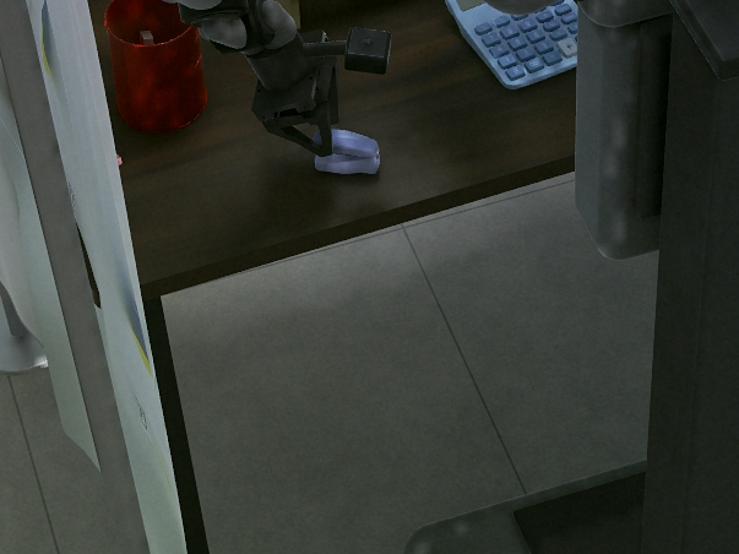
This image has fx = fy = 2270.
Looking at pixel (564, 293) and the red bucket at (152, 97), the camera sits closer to the red bucket at (152, 97).
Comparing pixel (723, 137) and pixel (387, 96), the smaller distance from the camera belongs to pixel (723, 137).
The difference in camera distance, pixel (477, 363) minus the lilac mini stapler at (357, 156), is 0.79 m.
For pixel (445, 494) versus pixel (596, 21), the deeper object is pixel (445, 494).
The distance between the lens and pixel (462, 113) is 2.38 m.
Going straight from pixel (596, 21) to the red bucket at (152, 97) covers 0.64 m.
